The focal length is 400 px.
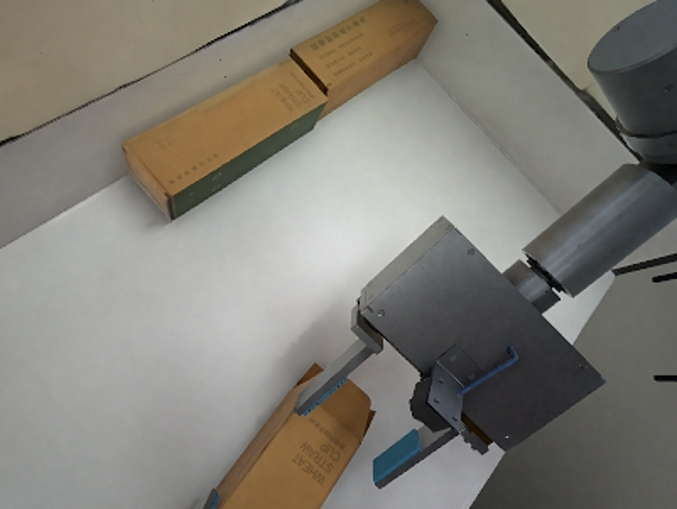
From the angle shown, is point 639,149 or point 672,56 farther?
point 639,149

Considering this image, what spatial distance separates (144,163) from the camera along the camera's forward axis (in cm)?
36.2

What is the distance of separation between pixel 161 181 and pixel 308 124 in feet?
0.610

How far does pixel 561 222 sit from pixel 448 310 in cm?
9.2

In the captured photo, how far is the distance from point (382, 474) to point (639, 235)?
0.239 meters

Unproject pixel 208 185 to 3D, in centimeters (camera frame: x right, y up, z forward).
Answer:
(-13.3, 7.1, 40.3)

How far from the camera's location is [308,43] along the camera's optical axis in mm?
455

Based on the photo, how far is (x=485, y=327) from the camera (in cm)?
26.7

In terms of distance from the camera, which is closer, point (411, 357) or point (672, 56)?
point (672, 56)

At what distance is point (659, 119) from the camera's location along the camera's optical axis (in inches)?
8.63

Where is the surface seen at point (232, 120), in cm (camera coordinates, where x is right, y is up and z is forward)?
(-10.9, 13.6, 40.1)

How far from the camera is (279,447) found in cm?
33.6

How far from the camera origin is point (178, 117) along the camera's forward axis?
0.384m

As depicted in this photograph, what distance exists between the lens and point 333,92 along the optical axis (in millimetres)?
463

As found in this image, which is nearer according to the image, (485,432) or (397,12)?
(485,432)

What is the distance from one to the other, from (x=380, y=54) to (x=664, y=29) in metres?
0.331

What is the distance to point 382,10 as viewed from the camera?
50.4 centimetres

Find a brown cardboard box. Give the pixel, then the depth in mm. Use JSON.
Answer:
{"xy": [328, 56], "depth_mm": 459}
